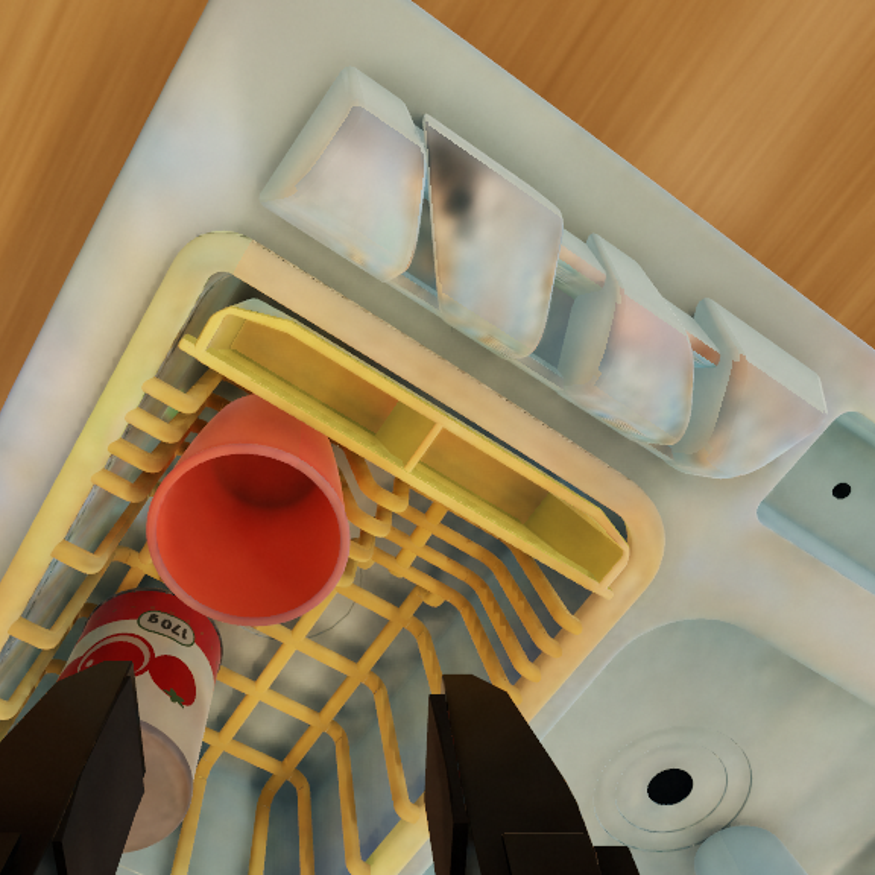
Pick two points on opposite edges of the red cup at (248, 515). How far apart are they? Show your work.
Real size ≈ 4.2 cm
Edges: (171, 469), (343, 572)
Apparent size = sqrt((343 - 171)^2 + (572 - 469)^2) = 200 px
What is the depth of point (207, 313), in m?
0.184
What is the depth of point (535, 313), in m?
0.146
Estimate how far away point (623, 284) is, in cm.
14.5
